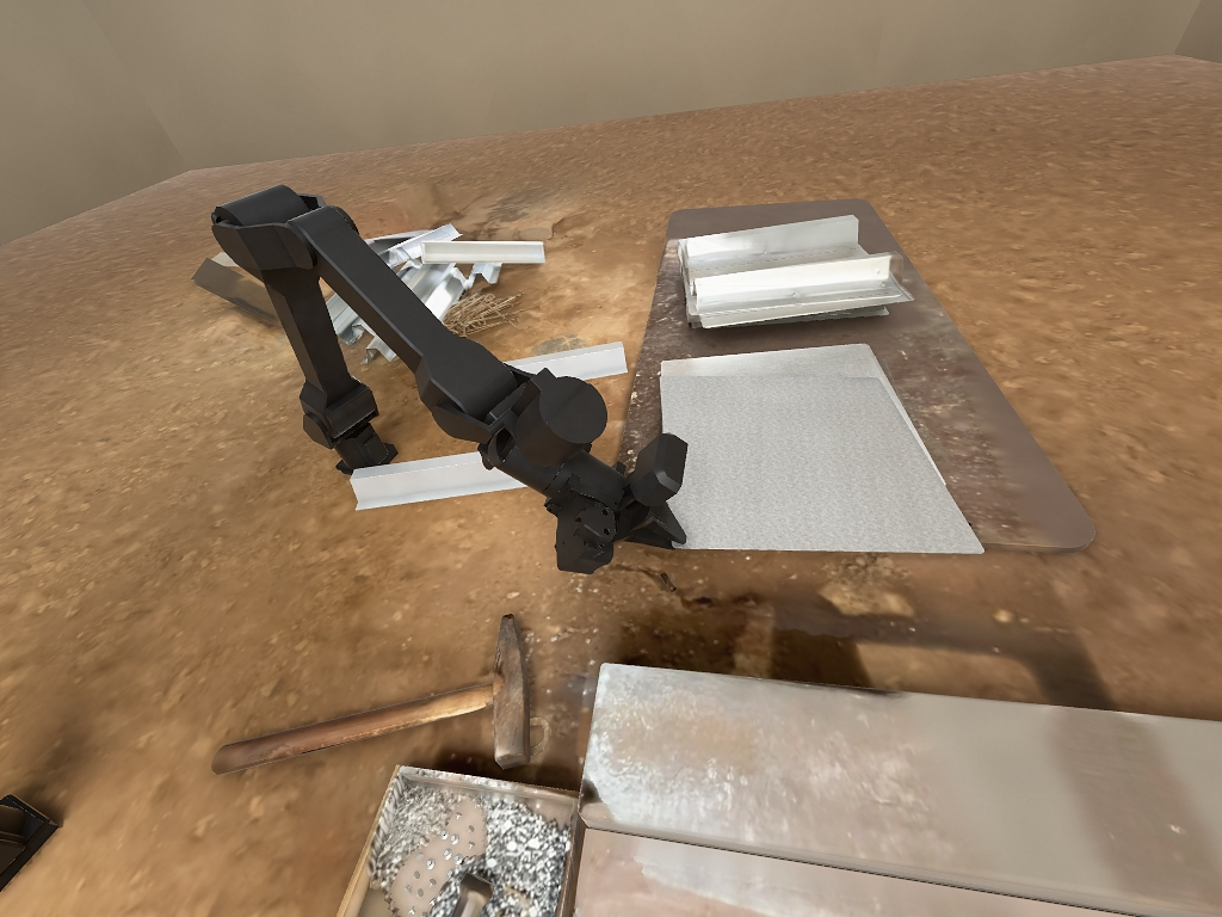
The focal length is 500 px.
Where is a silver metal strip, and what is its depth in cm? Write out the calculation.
Pixel: (523, 253)
Endpoints: (421, 252), (546, 252)
Span in pixels = 546 - 421 = 125 px
Physical span ≈ 29.5 cm
Depth = focal length × physical span / span in pixels = 500 × 29.5 / 125 = 118.0 cm
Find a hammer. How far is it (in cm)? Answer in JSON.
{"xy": [513, 703], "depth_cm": 45.3}
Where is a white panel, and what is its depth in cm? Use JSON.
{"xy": [738, 456], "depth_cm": 60.6}
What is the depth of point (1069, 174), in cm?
124.1
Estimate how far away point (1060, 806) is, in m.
0.338
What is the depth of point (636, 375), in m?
0.833
